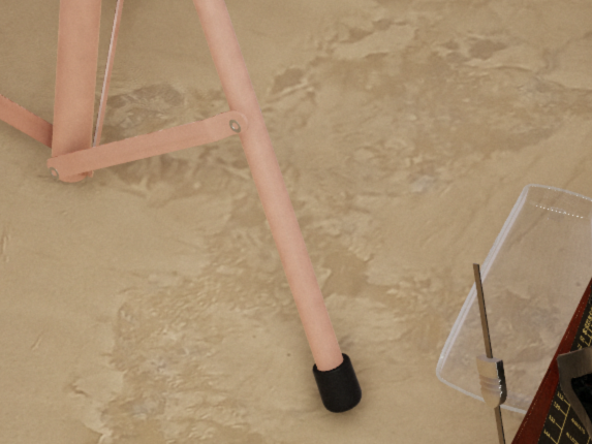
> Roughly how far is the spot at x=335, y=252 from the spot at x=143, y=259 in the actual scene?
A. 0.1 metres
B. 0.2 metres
A
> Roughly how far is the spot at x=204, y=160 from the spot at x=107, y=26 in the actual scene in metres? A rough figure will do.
0.1 metres
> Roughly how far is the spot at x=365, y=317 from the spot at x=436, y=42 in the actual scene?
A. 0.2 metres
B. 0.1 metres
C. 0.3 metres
A
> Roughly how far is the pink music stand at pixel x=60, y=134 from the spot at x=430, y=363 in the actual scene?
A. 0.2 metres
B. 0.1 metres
A
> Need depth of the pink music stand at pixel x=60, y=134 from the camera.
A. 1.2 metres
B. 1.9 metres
A
